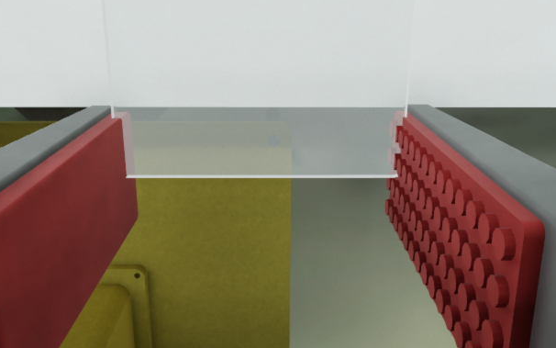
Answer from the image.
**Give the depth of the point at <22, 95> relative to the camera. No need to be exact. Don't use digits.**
twelve centimetres

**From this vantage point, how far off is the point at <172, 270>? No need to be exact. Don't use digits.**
sixty-three centimetres

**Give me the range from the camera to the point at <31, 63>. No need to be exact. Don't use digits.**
twelve centimetres

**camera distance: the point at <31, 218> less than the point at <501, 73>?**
yes

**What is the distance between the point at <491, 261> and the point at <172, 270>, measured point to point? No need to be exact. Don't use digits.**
sixty centimetres

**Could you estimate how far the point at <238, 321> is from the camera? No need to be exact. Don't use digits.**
sixty-five centimetres

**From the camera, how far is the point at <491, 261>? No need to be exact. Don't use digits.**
six centimetres

